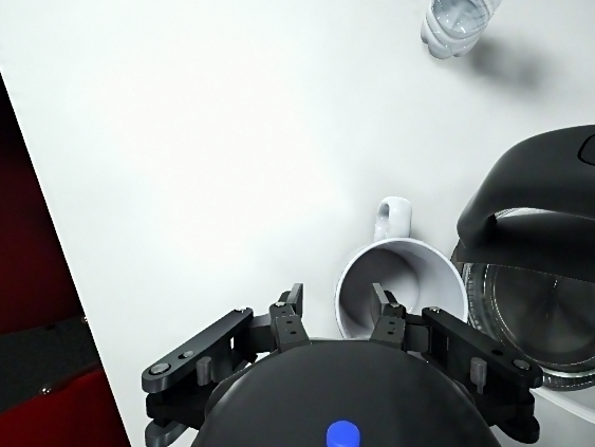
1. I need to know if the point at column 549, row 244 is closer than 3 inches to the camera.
no
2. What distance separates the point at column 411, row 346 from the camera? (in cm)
13.4 centimetres
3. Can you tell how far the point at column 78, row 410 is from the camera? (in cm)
39.6 centimetres
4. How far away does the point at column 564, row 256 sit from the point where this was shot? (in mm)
129 millimetres
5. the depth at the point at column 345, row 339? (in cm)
11.7 centimetres
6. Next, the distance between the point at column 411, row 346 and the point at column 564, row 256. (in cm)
9.4 centimetres
